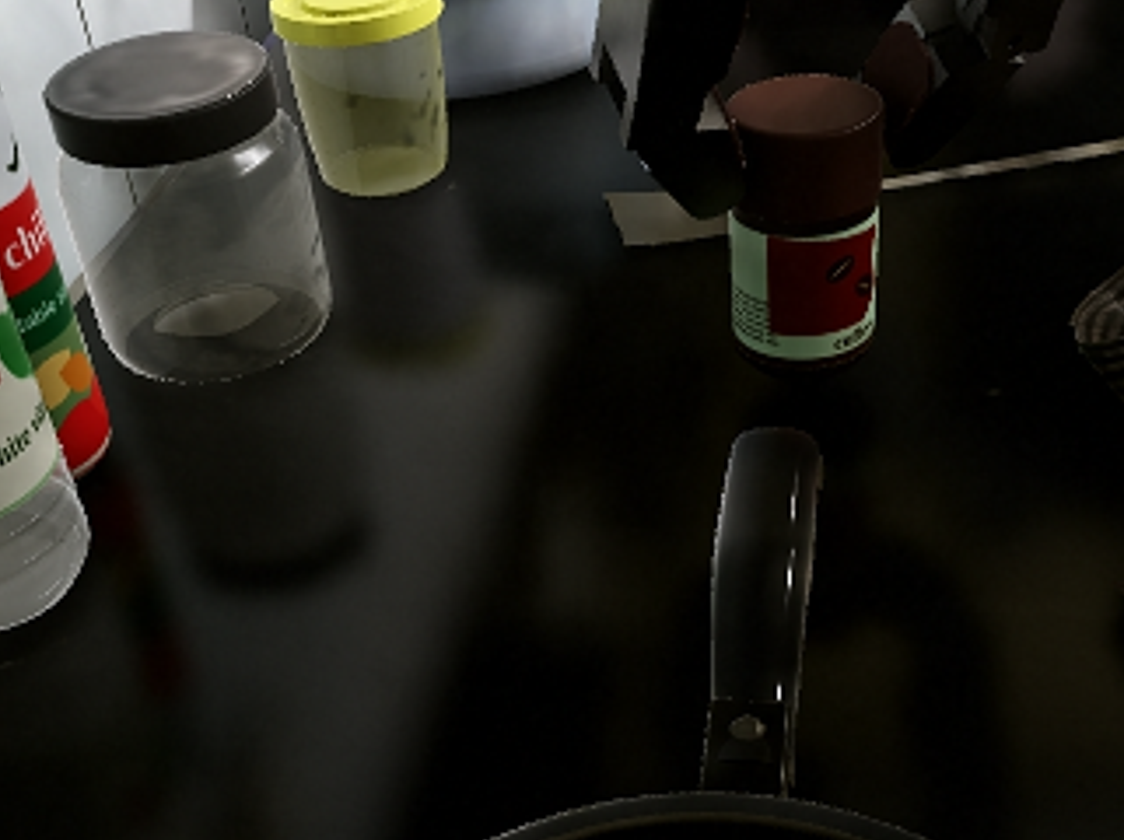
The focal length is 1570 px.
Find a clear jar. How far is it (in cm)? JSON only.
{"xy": [232, 285], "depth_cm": 61.1}
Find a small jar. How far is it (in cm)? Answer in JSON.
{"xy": [814, 267], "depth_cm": 54.3}
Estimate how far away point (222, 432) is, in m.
0.606
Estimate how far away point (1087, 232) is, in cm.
67.9
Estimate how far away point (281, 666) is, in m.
0.494
